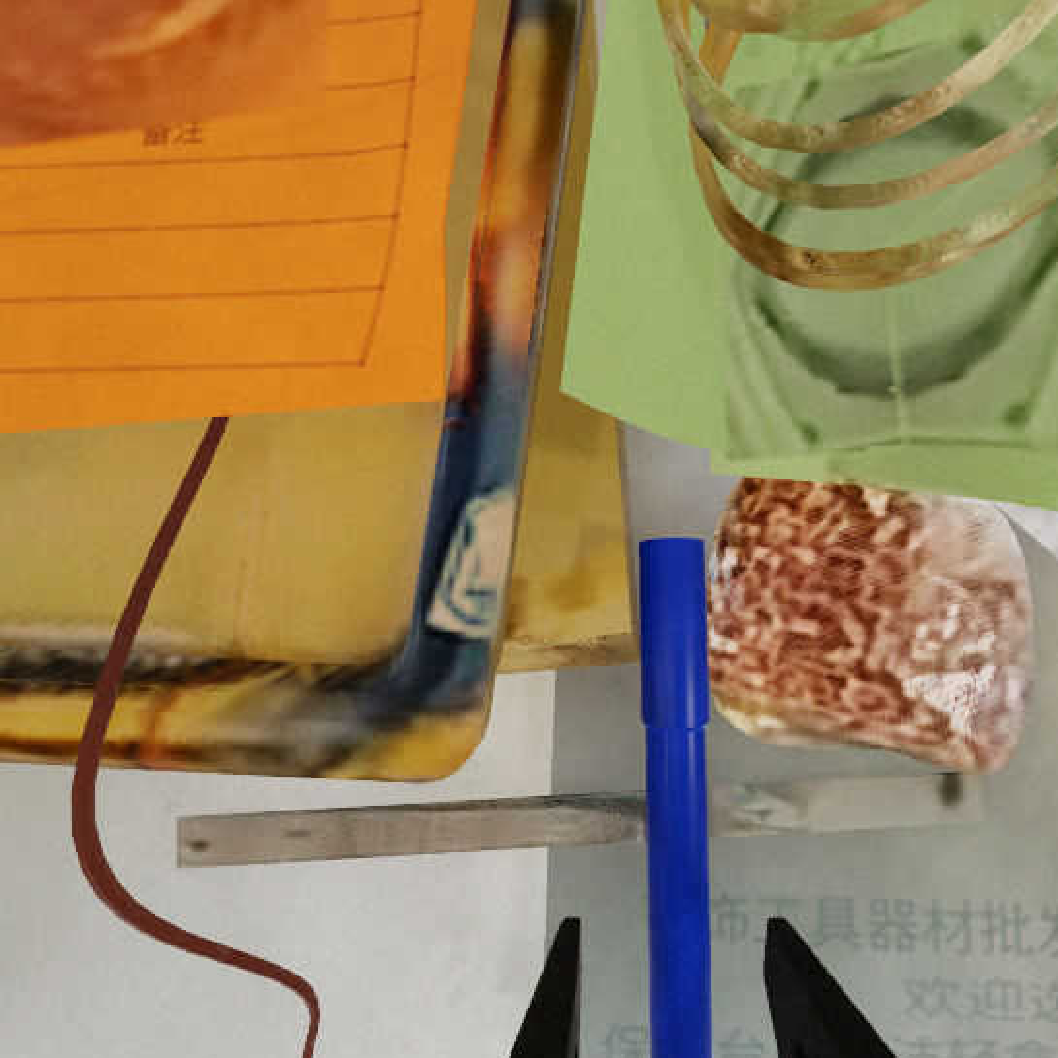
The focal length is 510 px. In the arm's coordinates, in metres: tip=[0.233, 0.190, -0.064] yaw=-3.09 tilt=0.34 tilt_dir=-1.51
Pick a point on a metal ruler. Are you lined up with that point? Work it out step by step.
Metal ruler: pixel (274, 827)
Going straight down, the gripper lands at: (667, 912)
Offset right in the image ≈ -0.080 m
Offset up in the image ≈ 0.014 m
Image right, in the arm's axes = (cos(yaw), sin(yaw)) = (cos(-3.09), sin(-3.09)) = (-0.999, -0.052)
Image up, in the arm's axes = (-sin(yaw), cos(yaw)) = (0.052, -0.999)
Move = offset right × image right + offset up × image up = -0.080 × (-0.999, -0.052) + 0.014 × (0.052, -0.999) = (0.081, -0.010) m
Goal = tip + move = (0.233, 0.190) + (0.081, -0.010) = (0.314, 0.180) m
Distance to move = √(0.081² + (-0.010)²) = 0.082 m
Lined up (within 0.02 m)? 0.082 ≥ 0.02, so no
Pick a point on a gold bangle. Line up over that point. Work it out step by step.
Gold bangle: pixel (734, 160)
Going straight down, the gripper lands at: (667, 912)
Offset right in the image ≈ 0.009 m
Offset up in the image ≈ 0.132 m
Image right, in the arm's axes = (cos(yaw), sin(yaw)) = (cos(-3.09), sin(-3.09)) = (-0.999, -0.052)
Image up, in the arm's axes = (-sin(yaw), cos(yaw)) = (0.052, -0.999)
Move = offset right × image right + offset up × image up = 0.009 × (-0.999, -0.052) + 0.132 × (0.052, -0.999) = (-0.002, -0.132) m
Goal = tip + move = (0.233, 0.190) + (-0.002, -0.132) = (0.231, 0.058) m
Distance to move = √((-0.002)² + (-0.132)²) = 0.132 m
Lined up to begin with (within 0.02 m)? 0.132 ≥ 0.02, so no
